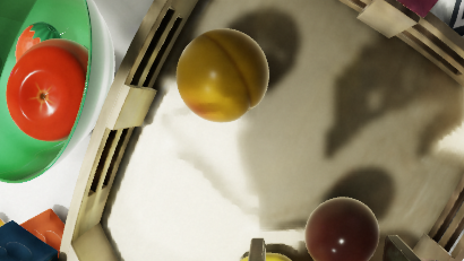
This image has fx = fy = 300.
Looking at the picture, what's the actual width of the yellow orange fruit at (224,77) (m)? Digits only. 0.057
Measure how far the yellow orange fruit at (224,77) and the dark red plum at (344,222) are from each other. Give it in m. Digits only. 0.116
Depth of the dark red plum at (344,222) from the viewer (m)? Digits only. 0.191
Estimate how far from the lens the yellow orange fruit at (224,77) is. Give it in m. Digits only. 0.160
